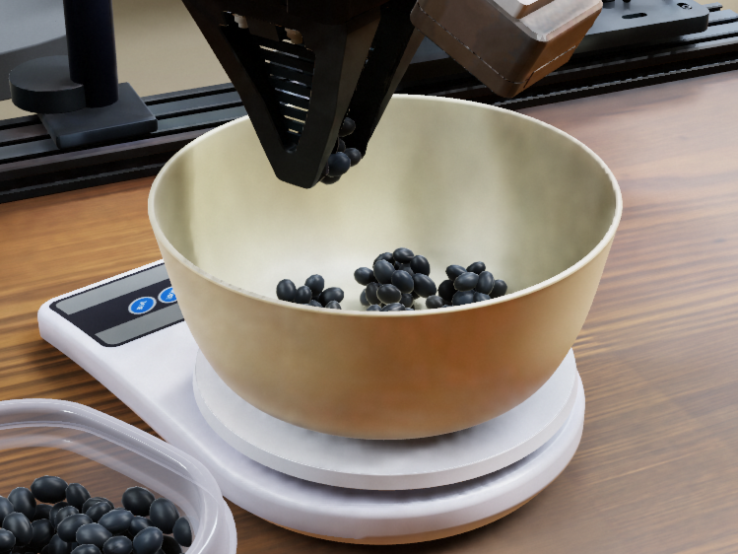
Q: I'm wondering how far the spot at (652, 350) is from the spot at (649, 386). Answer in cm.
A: The spot at (652, 350) lies at a distance from the spot at (649, 386) of about 2.7 cm.
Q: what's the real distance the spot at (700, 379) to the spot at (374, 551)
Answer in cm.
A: The segment joining the spot at (700, 379) and the spot at (374, 551) has a length of 17.0 cm.
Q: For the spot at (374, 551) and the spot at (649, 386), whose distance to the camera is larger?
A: Of the pair the spot at (374, 551) and the spot at (649, 386), the one farther out is the spot at (649, 386).
